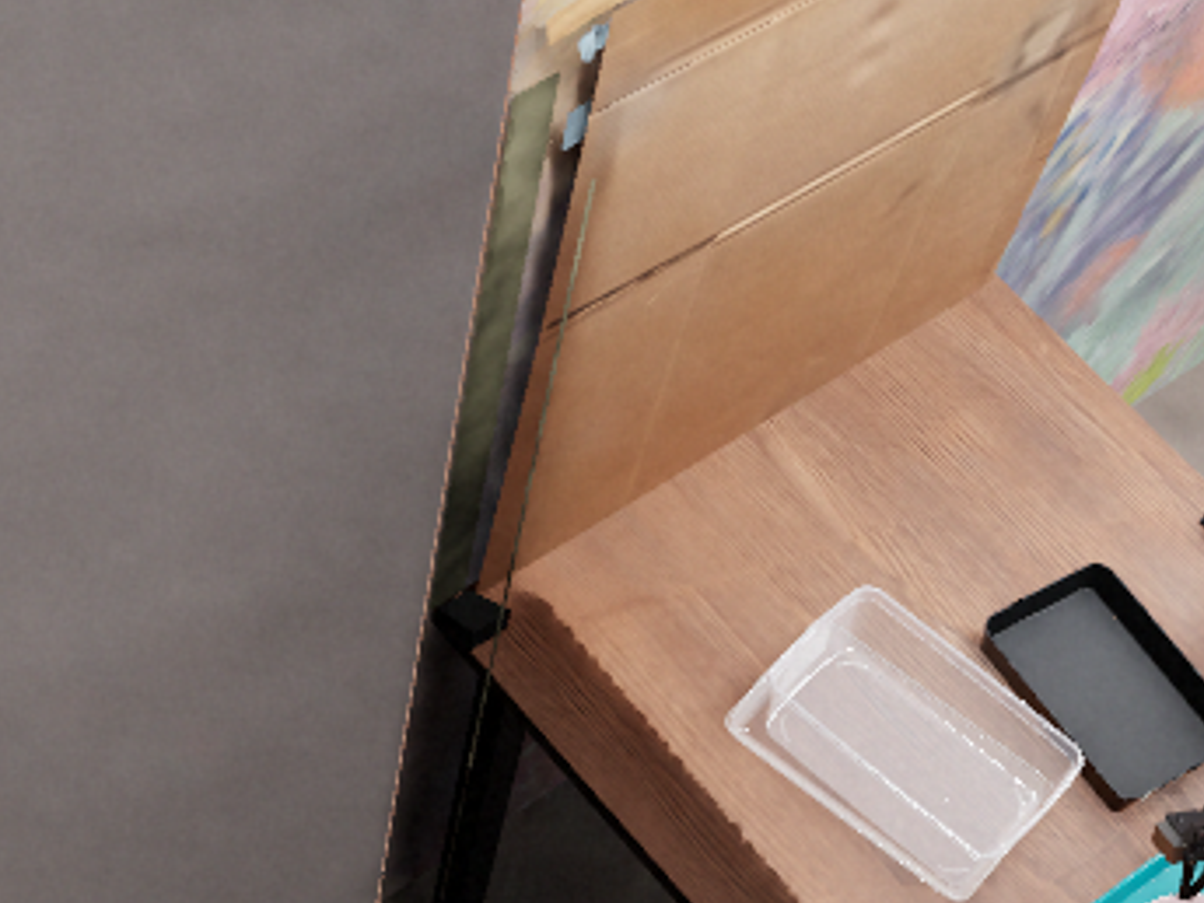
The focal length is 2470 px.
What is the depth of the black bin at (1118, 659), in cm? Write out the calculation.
Real span ≈ 26.8 cm
Edge pixels: (1034, 591), (1183, 776)
Apparent span = sqrt((1183 - 1034)^2 + (776 - 591)^2) = 238 px
Depth = focal length * real span / apparent span = 2470 * 26.8 / 238 = 278.1 cm
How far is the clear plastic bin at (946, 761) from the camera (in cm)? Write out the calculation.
Real span ≈ 20.4 cm
Edge pixels: (854, 808), (972, 663)
Apparent span = sqrt((972 - 854)^2 + (808 - 663)^2) = 187 px
Depth = focal length * real span / apparent span = 2470 * 20.4 / 187 = 269.5 cm
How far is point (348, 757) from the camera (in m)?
2.928
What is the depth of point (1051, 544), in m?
2.897
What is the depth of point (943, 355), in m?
3.015
